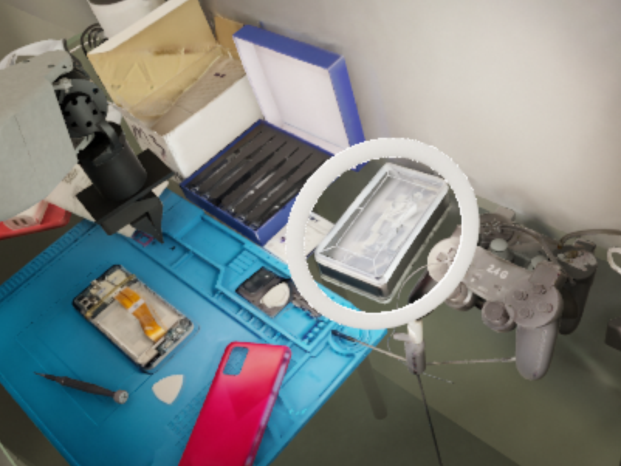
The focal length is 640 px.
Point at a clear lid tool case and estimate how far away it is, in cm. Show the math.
Location: (370, 229)
Edges: (345, 287), (419, 172)
Apparent size = sqrt((419 - 345)^2 + (287 - 172)^2) = 137 px
Actual size ≈ 16.2 cm
Depth = focal length * actual size / apparent size = 640 * 16.2 / 137 = 75.7 cm
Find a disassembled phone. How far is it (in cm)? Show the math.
Location: (144, 333)
Edges: (111, 339), (154, 291)
Apparent size = sqrt((154 - 111)^2 + (339 - 291)^2) = 64 px
Actual size ≈ 7.2 cm
Depth = focal length * actual size / apparent size = 640 * 7.2 / 64 = 72.0 cm
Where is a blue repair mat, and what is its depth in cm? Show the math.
Location: (48, 335)
Edges: (59, 453), (248, 240)
Apparent size = sqrt((248 - 59)^2 + (453 - 240)^2) = 285 px
Actual size ≈ 31.0 cm
Depth = focal length * actual size / apparent size = 640 * 31.0 / 285 = 69.6 cm
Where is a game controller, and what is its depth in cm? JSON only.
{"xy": [535, 341], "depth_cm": 56.6}
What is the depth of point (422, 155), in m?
0.473
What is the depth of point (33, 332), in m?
0.767
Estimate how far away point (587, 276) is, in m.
0.612
